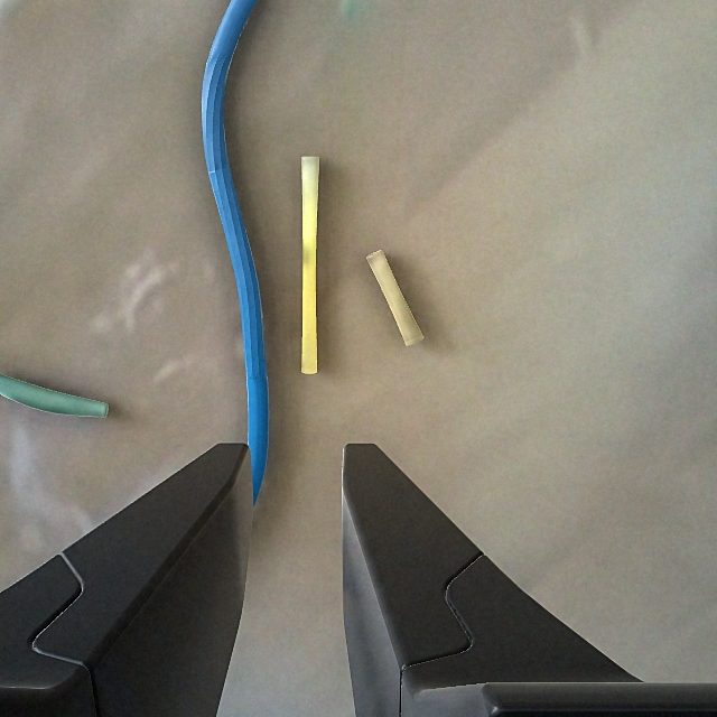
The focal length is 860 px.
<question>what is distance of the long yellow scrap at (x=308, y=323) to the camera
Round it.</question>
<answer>It's 15 centimeters away.</answer>
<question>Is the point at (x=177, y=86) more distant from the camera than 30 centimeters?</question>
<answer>no</answer>
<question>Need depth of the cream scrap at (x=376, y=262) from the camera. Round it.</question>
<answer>It's 14 centimeters away.</answer>
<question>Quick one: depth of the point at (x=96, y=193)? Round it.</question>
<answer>Around 15 centimeters.</answer>
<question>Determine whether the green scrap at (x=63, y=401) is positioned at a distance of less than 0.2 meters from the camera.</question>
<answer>yes</answer>
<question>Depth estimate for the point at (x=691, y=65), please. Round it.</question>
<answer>About 14 centimeters.</answer>
